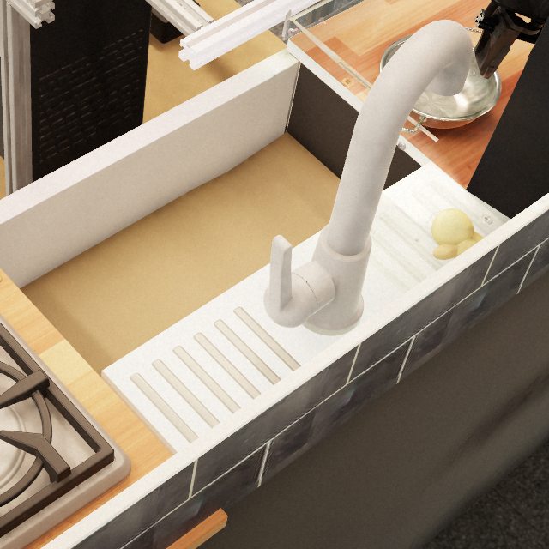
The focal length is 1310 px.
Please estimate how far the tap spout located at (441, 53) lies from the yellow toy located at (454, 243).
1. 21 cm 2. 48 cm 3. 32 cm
1
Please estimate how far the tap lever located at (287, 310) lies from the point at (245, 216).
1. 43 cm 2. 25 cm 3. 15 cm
2
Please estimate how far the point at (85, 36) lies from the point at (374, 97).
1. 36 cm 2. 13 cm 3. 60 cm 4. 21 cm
3
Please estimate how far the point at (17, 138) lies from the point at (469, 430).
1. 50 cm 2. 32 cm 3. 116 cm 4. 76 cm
1
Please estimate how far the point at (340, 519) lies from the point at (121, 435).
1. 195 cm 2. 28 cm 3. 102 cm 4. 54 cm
2
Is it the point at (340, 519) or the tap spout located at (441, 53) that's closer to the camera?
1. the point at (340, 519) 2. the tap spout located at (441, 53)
2
